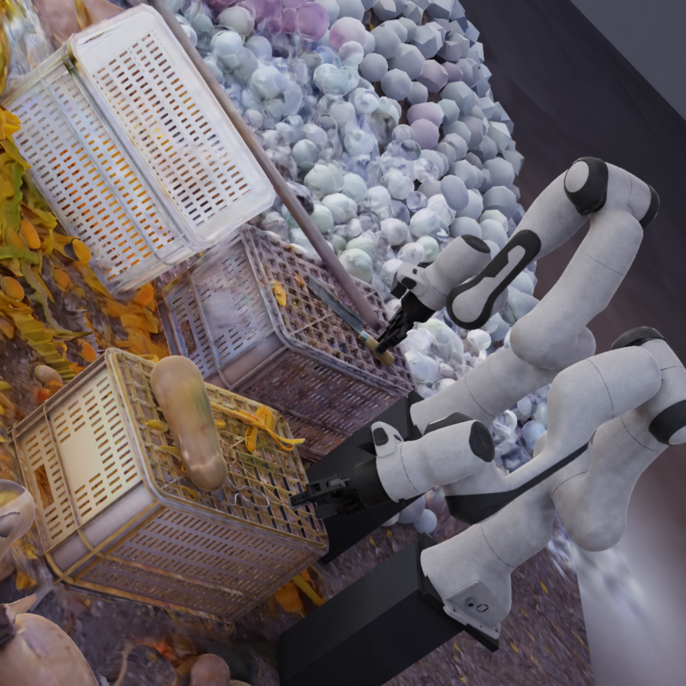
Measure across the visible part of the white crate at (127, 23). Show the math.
Actual span: about 51.3 cm
Edges: (62, 44), (198, 252)
Span in pixels = sqrt((198 - 62)^2 + (252 - 44)^2) = 249 px
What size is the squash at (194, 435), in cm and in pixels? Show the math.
Actual span: about 26.7 cm
Edges: (168, 356), (213, 491)
Span in pixels = sqrt((213 - 168)^2 + (491 - 356)^2) = 142 px
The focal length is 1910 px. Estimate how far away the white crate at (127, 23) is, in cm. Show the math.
Distance from the camera = focal length * actual span / span in pixels = 1910 * 51.3 / 249 = 393.5 cm
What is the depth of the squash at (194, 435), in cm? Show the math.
Distance from the camera = focal length * actual span / span in pixels = 1910 * 26.7 / 142 = 359.1 cm
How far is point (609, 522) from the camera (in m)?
3.44
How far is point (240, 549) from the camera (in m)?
3.50
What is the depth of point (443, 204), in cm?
525.0
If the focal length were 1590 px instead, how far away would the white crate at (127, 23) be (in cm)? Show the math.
Distance from the camera = focal length * actual span / span in pixels = 1590 * 51.3 / 249 = 327.6 cm
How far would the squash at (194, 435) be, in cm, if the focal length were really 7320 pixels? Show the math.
Distance from the camera = focal length * actual span / span in pixels = 7320 * 26.7 / 142 = 1376.4 cm
